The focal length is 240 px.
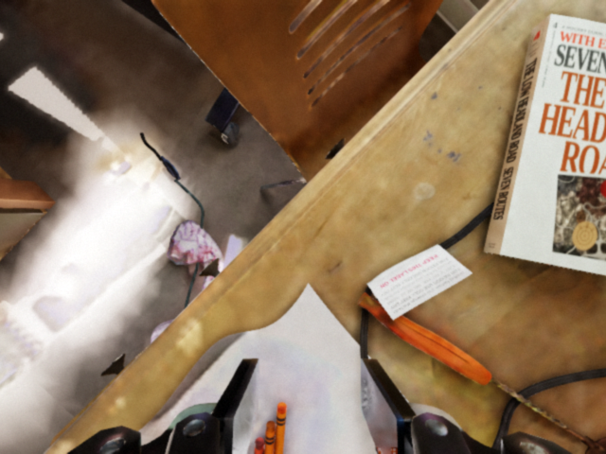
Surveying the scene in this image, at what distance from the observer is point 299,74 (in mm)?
338

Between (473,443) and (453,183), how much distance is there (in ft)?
0.587

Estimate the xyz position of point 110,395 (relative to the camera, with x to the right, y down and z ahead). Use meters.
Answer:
(-0.171, 0.149, 0.210)

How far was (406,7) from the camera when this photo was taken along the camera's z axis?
37.9 cm

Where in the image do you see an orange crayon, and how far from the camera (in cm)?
(277,450), 19.7 cm

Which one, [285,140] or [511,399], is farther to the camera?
[285,140]

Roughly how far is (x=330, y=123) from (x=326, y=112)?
0.138 ft

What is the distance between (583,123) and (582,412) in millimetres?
233

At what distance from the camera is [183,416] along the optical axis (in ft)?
0.234

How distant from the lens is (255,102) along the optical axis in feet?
1.032

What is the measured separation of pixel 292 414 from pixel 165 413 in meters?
0.106

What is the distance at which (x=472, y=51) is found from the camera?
0.193 meters

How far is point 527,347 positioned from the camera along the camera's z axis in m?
0.206

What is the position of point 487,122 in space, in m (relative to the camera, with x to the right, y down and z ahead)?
(0.145, -0.083, 0.196)

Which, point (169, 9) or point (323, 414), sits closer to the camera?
point (169, 9)

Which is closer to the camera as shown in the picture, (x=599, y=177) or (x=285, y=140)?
(x=599, y=177)

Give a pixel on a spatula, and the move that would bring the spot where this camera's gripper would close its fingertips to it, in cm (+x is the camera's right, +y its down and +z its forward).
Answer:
[465,364], offset (12.3, 4.0, 8.6)

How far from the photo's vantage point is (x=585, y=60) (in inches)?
6.99

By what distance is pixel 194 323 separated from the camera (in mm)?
204
